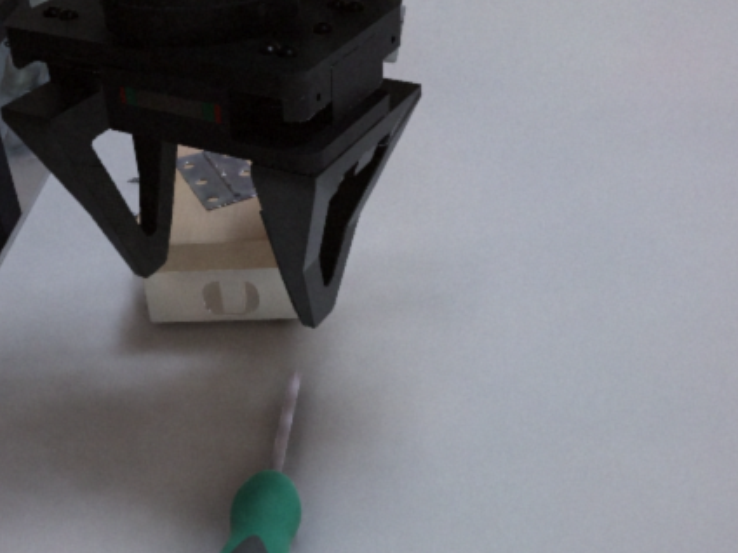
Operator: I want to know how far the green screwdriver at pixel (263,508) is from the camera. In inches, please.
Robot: About 14.2in
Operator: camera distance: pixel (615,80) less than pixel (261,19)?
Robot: No
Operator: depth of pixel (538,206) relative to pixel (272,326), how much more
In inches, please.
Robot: About 3.2in
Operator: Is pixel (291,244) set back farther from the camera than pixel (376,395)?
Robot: No
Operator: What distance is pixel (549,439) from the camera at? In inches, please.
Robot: About 16.6in
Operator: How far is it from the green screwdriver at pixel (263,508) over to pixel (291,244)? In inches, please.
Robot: About 4.4in
